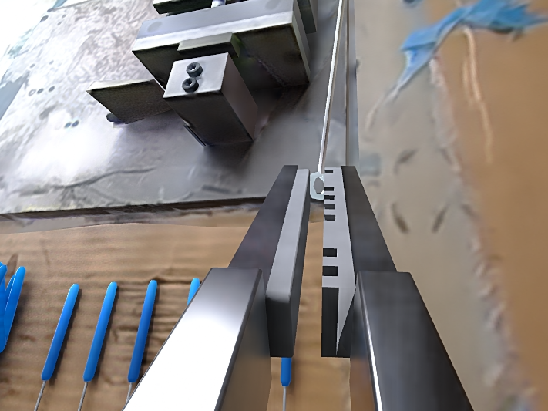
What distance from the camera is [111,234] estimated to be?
195 mm

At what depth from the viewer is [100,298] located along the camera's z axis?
0.589ft

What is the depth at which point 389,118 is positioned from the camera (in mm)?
159

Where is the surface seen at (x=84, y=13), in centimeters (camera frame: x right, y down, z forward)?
(-18.0, -18.8, 32.0)

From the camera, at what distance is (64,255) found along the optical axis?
0.200m

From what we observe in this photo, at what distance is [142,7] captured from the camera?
29.1cm

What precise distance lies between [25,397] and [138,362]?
2.50 inches

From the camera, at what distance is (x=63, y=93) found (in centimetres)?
26.6

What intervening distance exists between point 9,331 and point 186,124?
14.7 centimetres

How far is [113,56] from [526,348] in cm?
32.8

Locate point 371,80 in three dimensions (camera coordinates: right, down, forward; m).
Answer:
(0.059, -0.074, 0.172)

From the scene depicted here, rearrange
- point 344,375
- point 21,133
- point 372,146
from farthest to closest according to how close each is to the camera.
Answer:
point 21,133 → point 372,146 → point 344,375

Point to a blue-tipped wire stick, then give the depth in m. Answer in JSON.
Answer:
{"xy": [139, 338], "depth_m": 0.157}

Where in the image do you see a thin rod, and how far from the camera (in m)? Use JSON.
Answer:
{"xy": [327, 113], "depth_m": 0.077}

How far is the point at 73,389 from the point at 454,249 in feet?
0.617

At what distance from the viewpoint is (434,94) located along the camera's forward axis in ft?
0.513

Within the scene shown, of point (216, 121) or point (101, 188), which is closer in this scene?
point (216, 121)

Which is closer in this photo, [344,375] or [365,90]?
[344,375]

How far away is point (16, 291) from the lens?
0.631 feet
